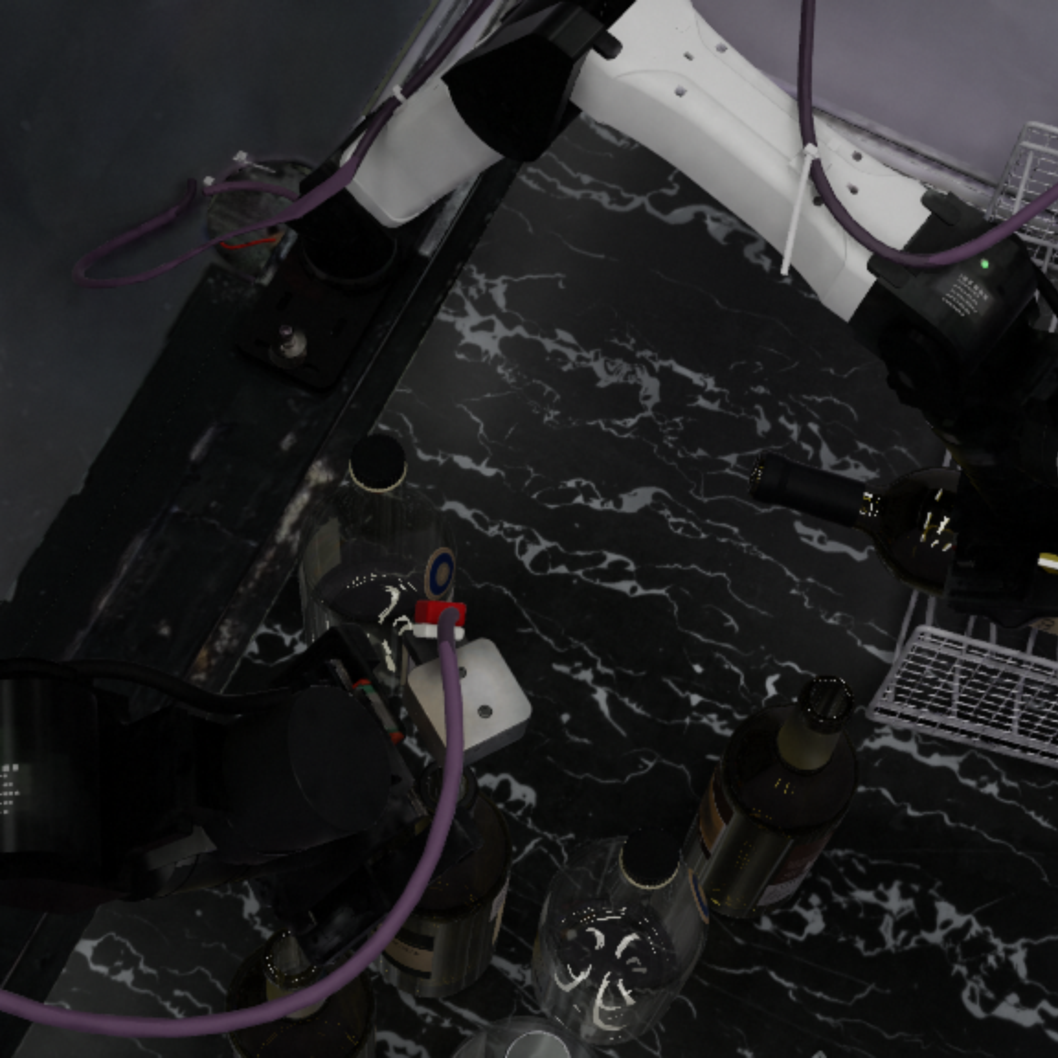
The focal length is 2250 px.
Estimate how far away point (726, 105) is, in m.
1.087
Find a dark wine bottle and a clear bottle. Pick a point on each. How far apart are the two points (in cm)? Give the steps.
Dark wine bottle: pixel (781, 787), depth ≈ 117.8 cm
Clear bottle: pixel (616, 922), depth ≈ 116.3 cm
Difference across the image ≈ 11.0 cm
Depth difference = 117.8 − 116.3 = 1.5 cm
Total distance = √(difference across the image² + depth difference²) = √(11.0² + 1.5²) = 11.1 cm
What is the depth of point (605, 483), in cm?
146.8
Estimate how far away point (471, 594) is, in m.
1.424
